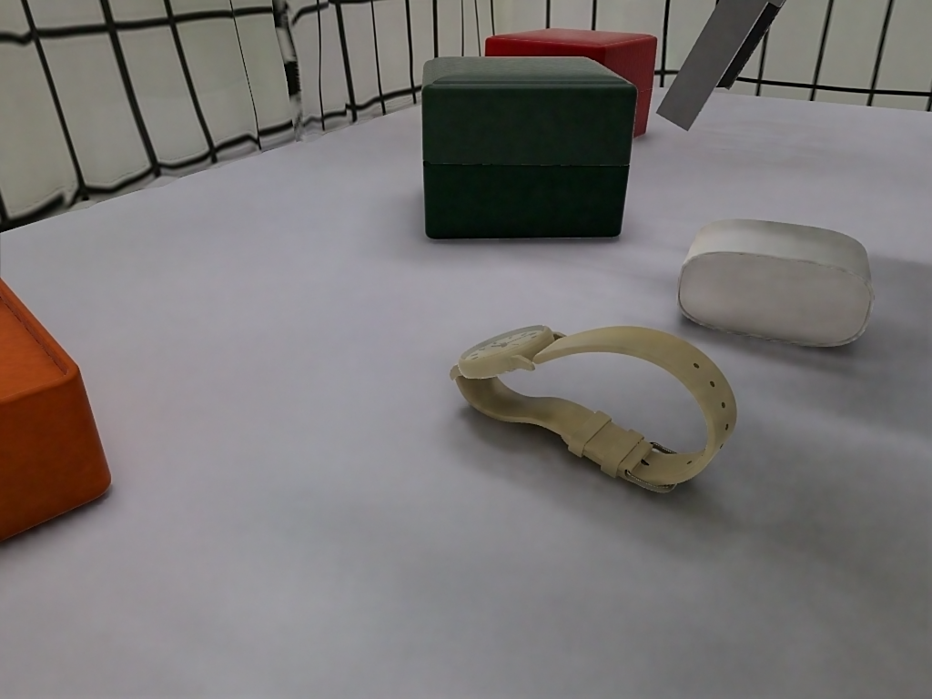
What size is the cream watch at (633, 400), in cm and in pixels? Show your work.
Real span ≈ 7.6 cm
Edge pixels: (498, 334), (723, 445)
Apparent span = √((723 − 498)² + (445 − 334)²) = 251 px
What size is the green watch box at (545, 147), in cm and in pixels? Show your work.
Real span ≈ 10.5 cm
Edge pixels: (422, 147), (631, 147)
Apparent span = 631 − 422 = 209 px
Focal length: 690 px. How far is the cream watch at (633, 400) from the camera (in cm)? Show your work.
Depth = focal length × real span / apparent span = 690 × 7.6 / 251 = 20.9 cm
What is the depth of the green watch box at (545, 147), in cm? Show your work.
Depth = focal length × real span / apparent span = 690 × 10.5 / 209 = 34.7 cm
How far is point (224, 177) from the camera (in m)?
0.479
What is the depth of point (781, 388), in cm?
24.5
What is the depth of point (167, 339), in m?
0.274
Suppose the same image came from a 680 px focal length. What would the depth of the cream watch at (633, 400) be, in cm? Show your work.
Depth = focal length × real span / apparent span = 680 × 7.6 / 251 = 20.6 cm
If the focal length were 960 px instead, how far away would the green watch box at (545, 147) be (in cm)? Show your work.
Depth = focal length × real span / apparent span = 960 × 10.5 / 209 = 48.2 cm
